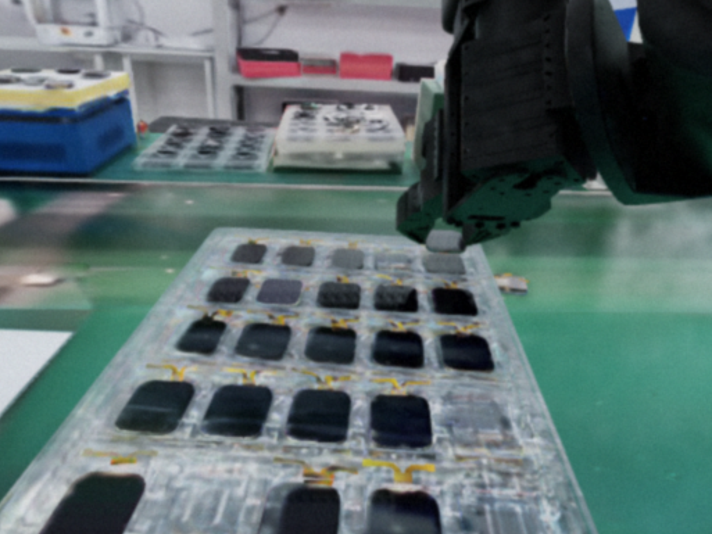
1. What's the camera depth reading for the clear tray seen at [512, 454]?
[1] 0.29m [2] 0.14m [3] 0.62m
[1] 0.29m
2. how far behind pixel [138, 420], depth-wise, is the watch screen seen at [444, 242]?
[1] 0.35m [2] 0.17m
[2] 0.17m
3. How far into the scene is the white sheet seen at [17, 357], counting from the camera?
[1] 0.45m [2] 0.87m
[1] 0.45m
4. Quick one: pixel [22, 103] or pixel [242, 296], which is farther out from the camera?
[1] pixel [242, 296] [2] pixel [22, 103]
[2] pixel [22, 103]
5. For this image, determine the depth of pixel [300, 524].
[1] 0.13m [2] 0.25m [3] 0.07m [4] 0.04m
[2] 0.25m
6. How far is pixel [72, 115] from where the picture was taken?
[1] 0.83m [2] 0.35m [3] 1.27m [4] 0.54m
[1] 0.83m
